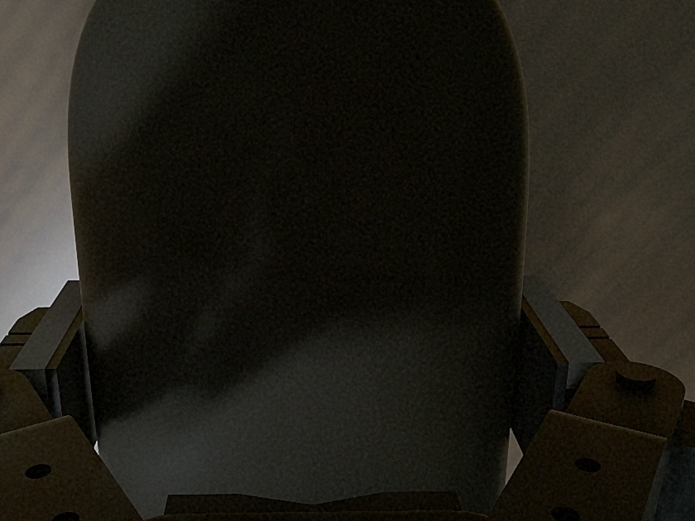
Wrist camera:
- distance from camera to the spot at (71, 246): 7.9 inches
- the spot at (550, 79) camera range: 7.6 inches
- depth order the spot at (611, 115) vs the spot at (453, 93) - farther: the spot at (611, 115)
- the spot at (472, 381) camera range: 5.0 inches
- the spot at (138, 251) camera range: 4.6 inches
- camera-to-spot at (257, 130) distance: 4.5 inches
